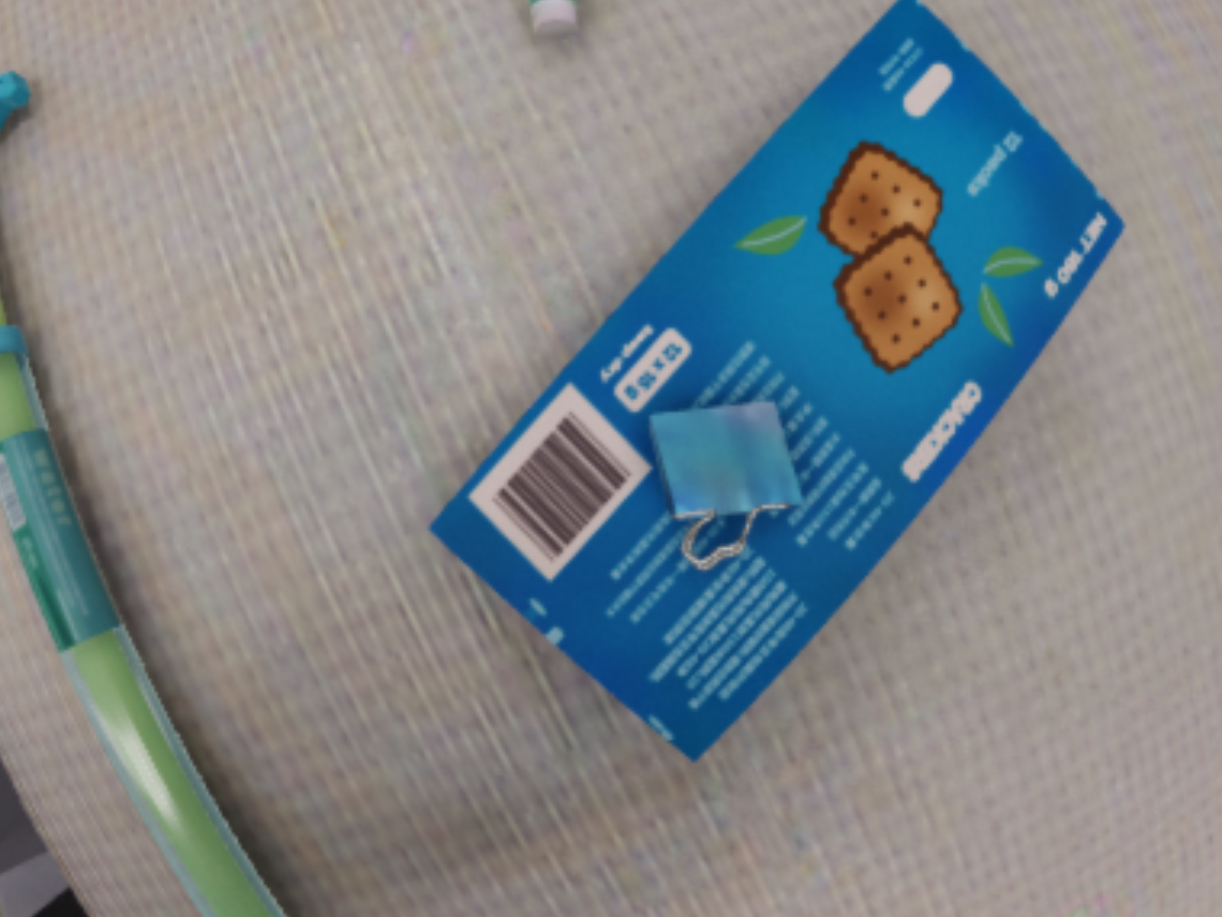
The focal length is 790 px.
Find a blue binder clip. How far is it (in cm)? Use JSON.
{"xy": [712, 484], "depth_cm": 19.2}
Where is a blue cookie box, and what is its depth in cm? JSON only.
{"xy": [802, 278], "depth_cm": 19.9}
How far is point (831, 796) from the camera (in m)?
0.253
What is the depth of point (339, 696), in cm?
25.5
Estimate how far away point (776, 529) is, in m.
0.198
